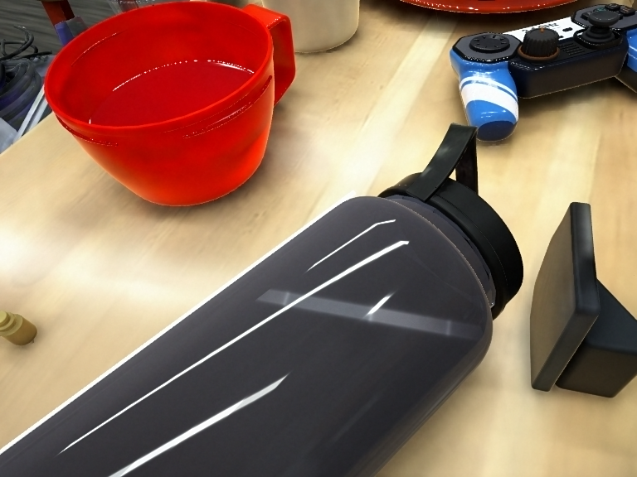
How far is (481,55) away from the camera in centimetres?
32.5

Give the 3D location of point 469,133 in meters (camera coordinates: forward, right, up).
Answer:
(0.199, 0.063, 0.044)

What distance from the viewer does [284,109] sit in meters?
0.377

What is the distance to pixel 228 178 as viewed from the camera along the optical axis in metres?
0.303

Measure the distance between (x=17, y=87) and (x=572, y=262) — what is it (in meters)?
0.859

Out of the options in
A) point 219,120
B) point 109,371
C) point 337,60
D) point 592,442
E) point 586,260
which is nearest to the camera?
point 109,371

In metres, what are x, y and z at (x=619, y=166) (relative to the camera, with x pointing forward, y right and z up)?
(0.304, 0.191, 0.046)

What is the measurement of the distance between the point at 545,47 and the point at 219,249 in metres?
0.245

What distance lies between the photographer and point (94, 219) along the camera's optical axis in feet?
1.054

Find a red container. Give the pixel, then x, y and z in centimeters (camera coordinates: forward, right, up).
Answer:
(191, 81), at (34.2, -9.1, 11.2)

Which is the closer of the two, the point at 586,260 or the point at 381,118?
the point at 586,260

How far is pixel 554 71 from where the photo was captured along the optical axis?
0.316 m

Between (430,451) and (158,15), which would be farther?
(158,15)

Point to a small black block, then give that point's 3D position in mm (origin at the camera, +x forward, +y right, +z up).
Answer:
(576, 305), at (174, 93, -24)

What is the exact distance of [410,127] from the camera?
0.349m

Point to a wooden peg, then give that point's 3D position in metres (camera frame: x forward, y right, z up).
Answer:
(20, 335), at (0.257, -0.160, -0.052)

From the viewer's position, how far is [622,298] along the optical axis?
0.809ft

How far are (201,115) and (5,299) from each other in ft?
0.540

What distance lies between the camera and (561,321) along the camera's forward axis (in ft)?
0.621

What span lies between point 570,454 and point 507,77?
0.232 metres
